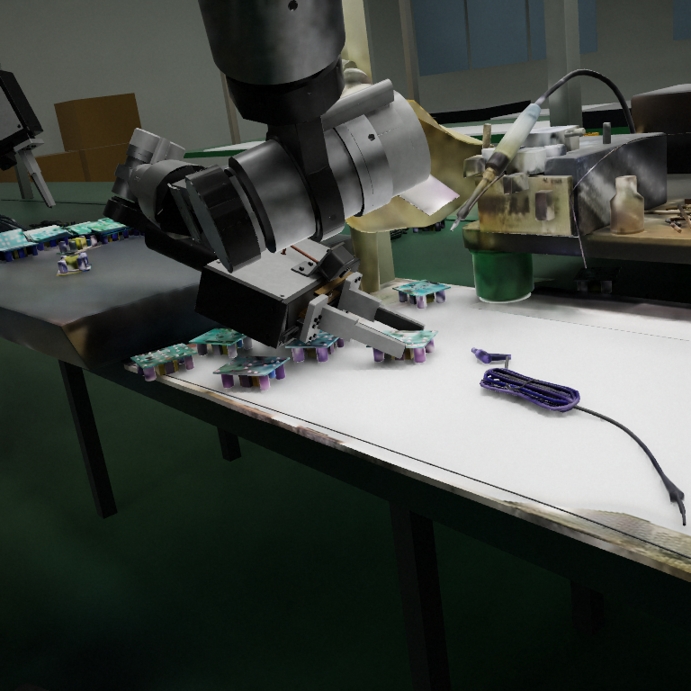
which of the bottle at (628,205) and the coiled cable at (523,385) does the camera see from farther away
Between the bottle at (628,205) and the coiled cable at (523,385), the greater distance from the camera belongs to the bottle.
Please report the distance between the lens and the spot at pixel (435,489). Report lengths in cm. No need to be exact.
The depth of the spot at pixel (435,489) is 50 cm.
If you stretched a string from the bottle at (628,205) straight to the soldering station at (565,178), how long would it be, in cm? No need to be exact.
Going straight from the bottle at (628,205) to the soldering station at (565,178) covers 6 cm.
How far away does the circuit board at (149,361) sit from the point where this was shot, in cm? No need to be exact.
By my estimate, the circuit board at (149,361) is 74 cm from the camera.
